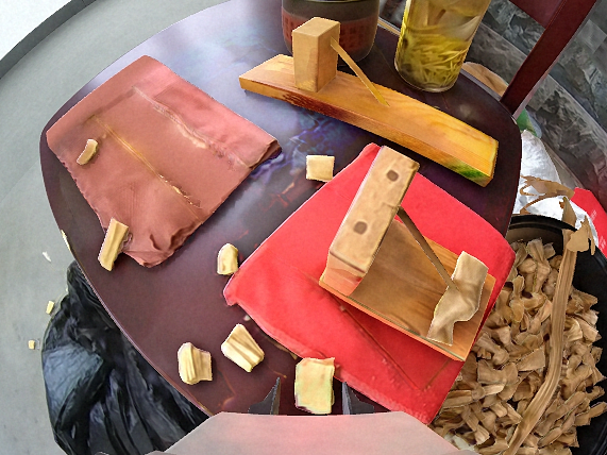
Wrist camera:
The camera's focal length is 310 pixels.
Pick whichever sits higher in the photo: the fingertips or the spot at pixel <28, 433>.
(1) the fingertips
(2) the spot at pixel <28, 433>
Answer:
1
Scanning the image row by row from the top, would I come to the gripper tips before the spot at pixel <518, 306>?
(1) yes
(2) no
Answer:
2
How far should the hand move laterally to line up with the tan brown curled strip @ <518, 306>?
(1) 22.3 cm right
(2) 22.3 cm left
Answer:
1
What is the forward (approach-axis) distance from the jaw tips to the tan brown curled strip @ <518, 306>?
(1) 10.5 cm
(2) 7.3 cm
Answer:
1
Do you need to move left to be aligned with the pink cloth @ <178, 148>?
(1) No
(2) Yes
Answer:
2
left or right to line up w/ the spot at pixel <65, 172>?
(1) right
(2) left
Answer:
2
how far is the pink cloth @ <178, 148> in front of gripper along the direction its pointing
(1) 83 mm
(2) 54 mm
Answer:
1
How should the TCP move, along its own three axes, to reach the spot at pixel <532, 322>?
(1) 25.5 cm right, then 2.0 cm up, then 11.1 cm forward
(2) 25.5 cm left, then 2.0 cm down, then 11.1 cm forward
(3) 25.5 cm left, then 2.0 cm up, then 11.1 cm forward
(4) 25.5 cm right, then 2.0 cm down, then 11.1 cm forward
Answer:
4
